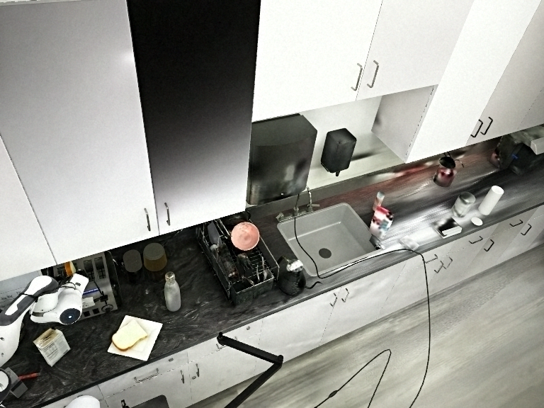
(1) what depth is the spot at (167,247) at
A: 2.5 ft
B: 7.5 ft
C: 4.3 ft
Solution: B: 7.5 ft
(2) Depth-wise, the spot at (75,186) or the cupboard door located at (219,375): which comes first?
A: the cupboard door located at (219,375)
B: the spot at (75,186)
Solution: B: the spot at (75,186)
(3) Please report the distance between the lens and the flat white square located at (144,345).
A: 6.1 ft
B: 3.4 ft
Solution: A: 6.1 ft
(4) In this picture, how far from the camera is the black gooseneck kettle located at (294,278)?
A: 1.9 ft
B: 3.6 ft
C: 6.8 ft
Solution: C: 6.8 ft
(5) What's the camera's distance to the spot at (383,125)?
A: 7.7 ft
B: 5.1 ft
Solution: A: 7.7 ft
